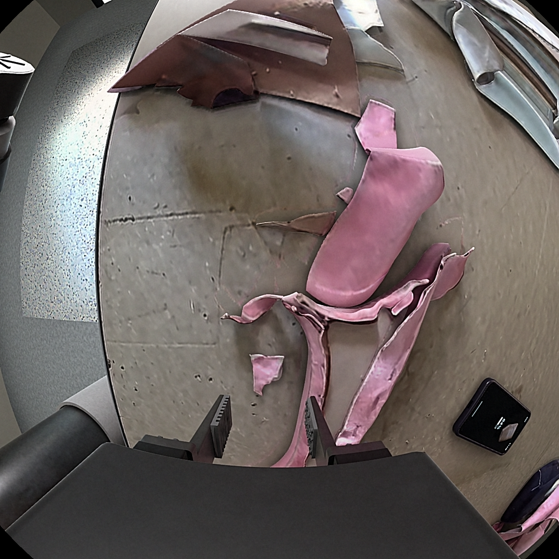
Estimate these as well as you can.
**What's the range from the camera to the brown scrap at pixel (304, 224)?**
I'd say 0.221 meters.

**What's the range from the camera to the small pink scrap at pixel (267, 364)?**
I'd say 0.226 meters.

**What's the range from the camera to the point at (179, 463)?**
I'd say 0.073 meters.

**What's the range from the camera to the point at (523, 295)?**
I'd say 0.226 meters.

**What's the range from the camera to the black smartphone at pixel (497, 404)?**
I'd say 0.219 meters.

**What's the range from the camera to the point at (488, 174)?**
I'd say 0.222 meters.

